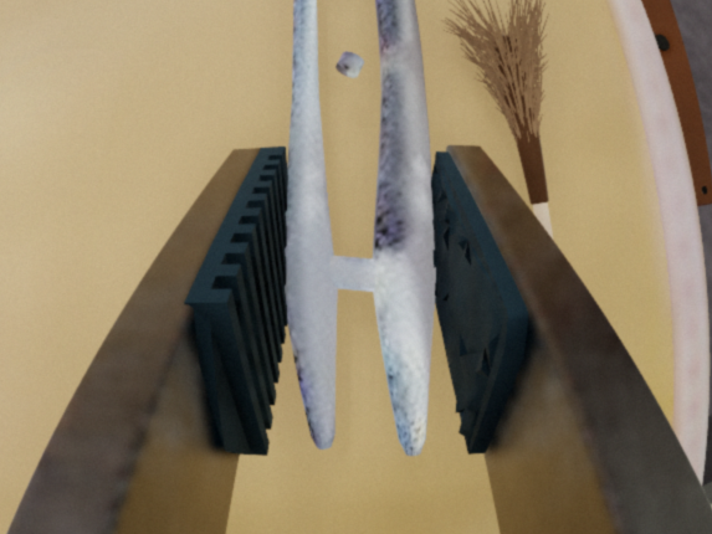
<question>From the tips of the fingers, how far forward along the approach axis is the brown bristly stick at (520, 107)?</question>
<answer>14 millimeters</answer>
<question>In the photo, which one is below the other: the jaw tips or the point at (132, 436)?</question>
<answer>The point at (132, 436)</answer>
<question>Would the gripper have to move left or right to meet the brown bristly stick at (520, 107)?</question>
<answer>Right</answer>
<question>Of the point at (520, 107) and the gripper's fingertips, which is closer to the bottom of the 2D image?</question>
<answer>The gripper's fingertips</answer>
